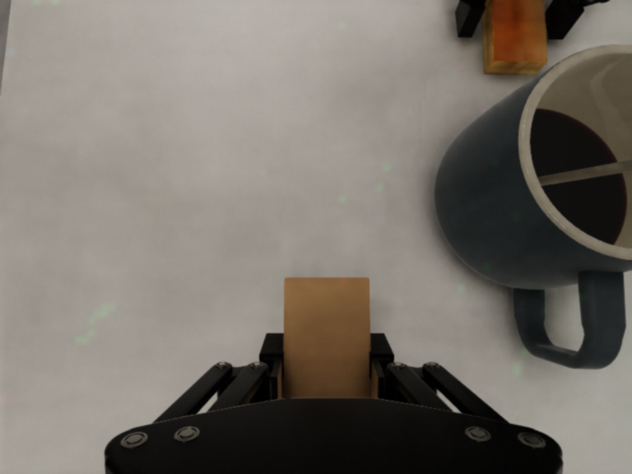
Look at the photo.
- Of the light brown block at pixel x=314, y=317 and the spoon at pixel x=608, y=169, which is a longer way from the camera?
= spoon
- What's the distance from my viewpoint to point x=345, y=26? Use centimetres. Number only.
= 23.6
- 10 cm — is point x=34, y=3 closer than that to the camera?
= No
